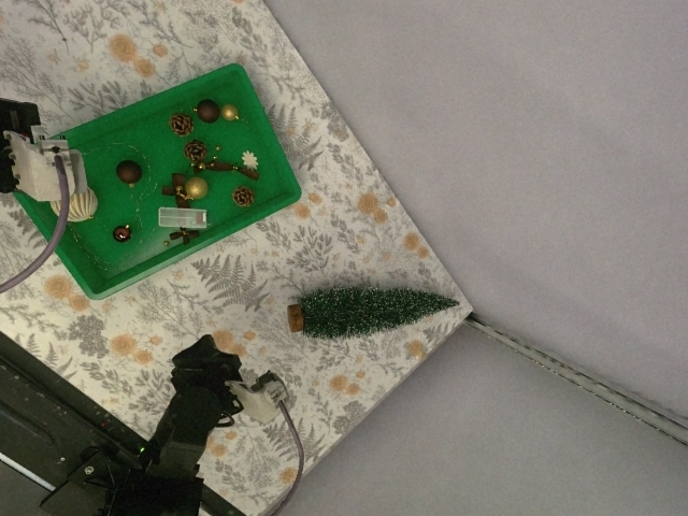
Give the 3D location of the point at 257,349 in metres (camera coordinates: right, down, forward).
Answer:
(-0.178, 0.189, 0.838)

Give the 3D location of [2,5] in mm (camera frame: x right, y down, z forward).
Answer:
(-504, -373, 602)

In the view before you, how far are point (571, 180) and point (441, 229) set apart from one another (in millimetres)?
390

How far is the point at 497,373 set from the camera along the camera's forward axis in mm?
874

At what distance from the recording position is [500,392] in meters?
0.833

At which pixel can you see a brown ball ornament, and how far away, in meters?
(208, 113), 0.684 meters

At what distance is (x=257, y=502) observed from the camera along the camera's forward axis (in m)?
0.908

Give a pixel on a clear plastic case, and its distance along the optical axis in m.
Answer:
(178,214), 0.717 m

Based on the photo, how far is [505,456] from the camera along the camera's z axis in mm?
726

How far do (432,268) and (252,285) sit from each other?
41.0 centimetres

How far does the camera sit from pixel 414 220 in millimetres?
911

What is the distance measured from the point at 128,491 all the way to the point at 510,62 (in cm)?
57.5

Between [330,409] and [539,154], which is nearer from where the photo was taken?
[539,154]

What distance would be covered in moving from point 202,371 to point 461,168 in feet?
1.512

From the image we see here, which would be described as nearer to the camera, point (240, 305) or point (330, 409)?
point (240, 305)

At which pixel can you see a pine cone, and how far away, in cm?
(177, 124), 68.1 cm

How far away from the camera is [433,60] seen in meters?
0.476

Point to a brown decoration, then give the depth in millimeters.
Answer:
(196,154), 694 millimeters

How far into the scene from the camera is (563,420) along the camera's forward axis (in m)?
0.712

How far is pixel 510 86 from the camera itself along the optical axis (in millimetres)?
411

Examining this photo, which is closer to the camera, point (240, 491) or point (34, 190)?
point (34, 190)
